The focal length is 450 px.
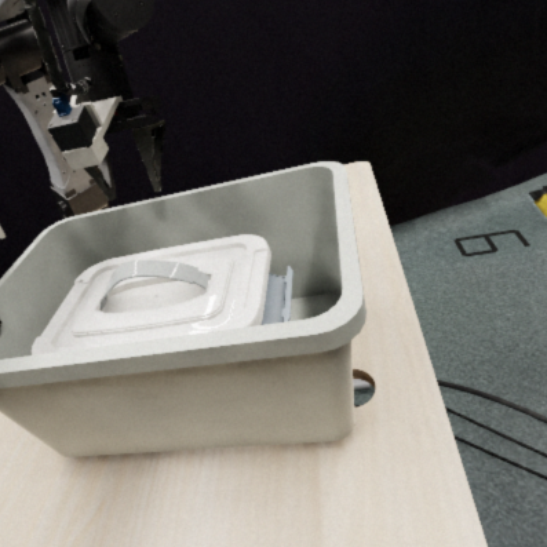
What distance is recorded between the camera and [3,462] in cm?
52.2

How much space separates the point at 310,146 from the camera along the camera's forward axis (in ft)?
5.38

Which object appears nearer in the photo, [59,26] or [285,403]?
[285,403]

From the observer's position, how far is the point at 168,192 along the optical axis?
1895 millimetres

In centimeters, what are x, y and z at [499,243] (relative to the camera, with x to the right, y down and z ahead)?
(74.1, -10.0, 153.9)

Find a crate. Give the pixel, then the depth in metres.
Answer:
(168, 408), 0.410 metres

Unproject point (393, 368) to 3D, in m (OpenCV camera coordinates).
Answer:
(0.127, 0.102, 0.494)

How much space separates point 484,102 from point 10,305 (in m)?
1.57

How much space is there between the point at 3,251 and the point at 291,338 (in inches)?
84.09

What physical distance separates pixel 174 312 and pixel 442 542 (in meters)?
0.29

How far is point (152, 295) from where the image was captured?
477 mm

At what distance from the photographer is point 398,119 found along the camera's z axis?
60.54 inches

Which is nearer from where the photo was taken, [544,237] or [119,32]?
[119,32]

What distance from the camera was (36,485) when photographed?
484mm

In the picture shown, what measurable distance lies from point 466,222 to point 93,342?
1.53 m

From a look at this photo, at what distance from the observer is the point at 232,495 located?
424mm

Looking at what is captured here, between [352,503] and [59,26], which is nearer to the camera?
[352,503]

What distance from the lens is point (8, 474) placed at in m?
0.51
